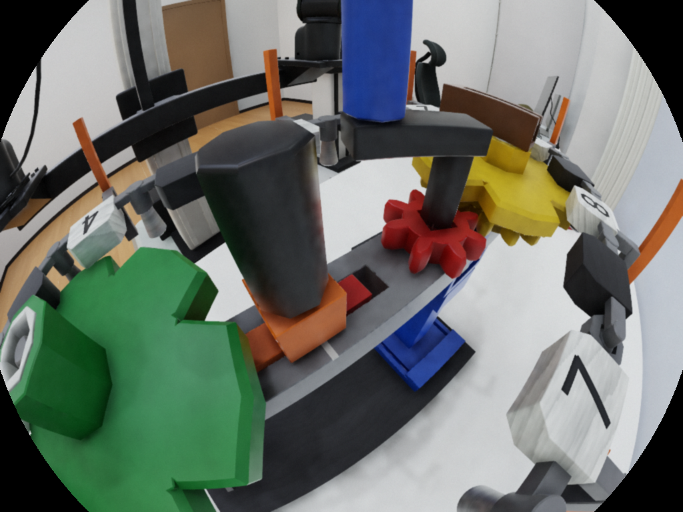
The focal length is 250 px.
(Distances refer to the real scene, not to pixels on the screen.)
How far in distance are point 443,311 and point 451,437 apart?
0.116m

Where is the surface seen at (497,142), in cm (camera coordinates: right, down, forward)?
(6.5, -4.7, 8.1)

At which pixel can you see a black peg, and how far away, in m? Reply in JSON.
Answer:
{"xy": [266, 218], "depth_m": 0.029}

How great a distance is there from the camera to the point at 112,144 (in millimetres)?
257

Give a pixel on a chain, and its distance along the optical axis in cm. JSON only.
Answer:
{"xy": [578, 365], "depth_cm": 2.4}

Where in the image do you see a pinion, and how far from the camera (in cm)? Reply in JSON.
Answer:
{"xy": [399, 227], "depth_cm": 7.9}

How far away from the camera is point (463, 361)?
174 mm

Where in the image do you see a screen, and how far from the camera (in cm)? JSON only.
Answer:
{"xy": [547, 95], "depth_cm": 88.9}

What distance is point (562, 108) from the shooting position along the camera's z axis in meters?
0.088

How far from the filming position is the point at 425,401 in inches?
6.10

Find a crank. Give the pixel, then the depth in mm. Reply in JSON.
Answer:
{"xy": [382, 113], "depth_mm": 45}

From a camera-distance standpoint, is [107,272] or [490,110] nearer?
[107,272]

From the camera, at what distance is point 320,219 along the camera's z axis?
0.040 m

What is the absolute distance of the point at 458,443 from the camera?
0.442 ft

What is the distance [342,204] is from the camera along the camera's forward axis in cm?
32.8

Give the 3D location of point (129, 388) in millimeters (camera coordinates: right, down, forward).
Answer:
(-40, 25, 30)

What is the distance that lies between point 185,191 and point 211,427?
66 mm

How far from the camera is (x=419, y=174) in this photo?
0.094 metres

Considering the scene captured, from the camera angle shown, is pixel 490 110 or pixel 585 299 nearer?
pixel 585 299

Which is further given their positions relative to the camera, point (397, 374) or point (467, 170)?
point (397, 374)

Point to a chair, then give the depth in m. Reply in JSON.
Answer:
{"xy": [421, 69], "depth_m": 1.267}

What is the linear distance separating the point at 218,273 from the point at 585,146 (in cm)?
179.7

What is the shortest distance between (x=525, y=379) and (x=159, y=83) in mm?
773
